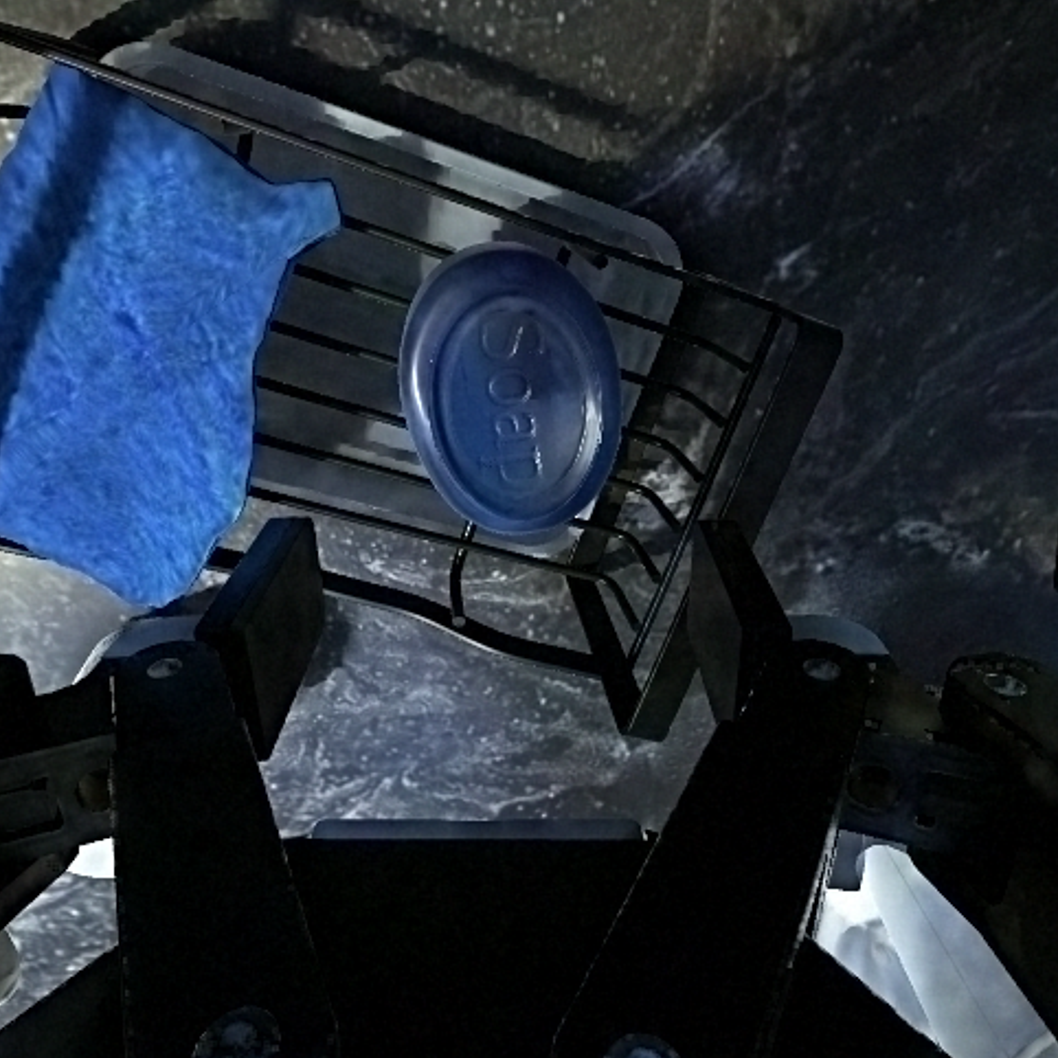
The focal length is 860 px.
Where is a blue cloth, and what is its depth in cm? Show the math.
Pixel: (148, 457)
Opposite edges: (41, 557), (192, 127)
Size in pixels = √((192 - 41)² + (557 - 127)²) = 456 px
Physical size ≈ 10.0 cm
Distance from the camera = focal length · physical size / size in pixels = 860 · 10.0 / 456 = 18.9 cm
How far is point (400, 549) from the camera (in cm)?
28.5
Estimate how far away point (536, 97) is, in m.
0.240
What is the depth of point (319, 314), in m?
0.249
